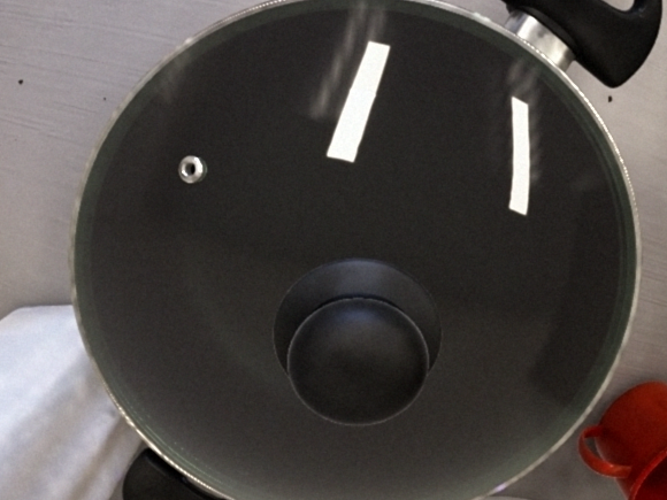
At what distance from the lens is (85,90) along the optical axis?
10.91 inches

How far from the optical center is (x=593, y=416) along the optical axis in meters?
0.34

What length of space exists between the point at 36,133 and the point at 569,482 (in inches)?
19.25

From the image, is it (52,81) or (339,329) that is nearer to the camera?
(339,329)

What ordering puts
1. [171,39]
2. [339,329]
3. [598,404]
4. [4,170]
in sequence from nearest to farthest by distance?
1. [339,329]
2. [171,39]
3. [4,170]
4. [598,404]

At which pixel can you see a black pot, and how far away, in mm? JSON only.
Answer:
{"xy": [610, 33], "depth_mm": 160}

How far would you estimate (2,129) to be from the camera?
0.29 metres

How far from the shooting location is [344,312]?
0.15 m

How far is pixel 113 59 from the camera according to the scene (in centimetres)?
27.1

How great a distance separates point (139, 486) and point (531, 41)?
0.938 feet

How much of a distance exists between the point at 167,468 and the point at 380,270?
0.17m

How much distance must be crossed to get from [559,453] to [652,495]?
0.09 metres

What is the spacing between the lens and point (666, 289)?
0.994 feet

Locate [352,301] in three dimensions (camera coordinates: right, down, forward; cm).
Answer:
(0.6, 1.6, 15.1)

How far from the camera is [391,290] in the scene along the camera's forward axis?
0.17 metres

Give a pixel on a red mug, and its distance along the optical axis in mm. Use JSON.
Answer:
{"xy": [662, 454], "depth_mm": 252}

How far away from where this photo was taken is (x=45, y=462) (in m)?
0.22

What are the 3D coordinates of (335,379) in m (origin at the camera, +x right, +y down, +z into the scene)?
(0.000, 0.039, 0.147)
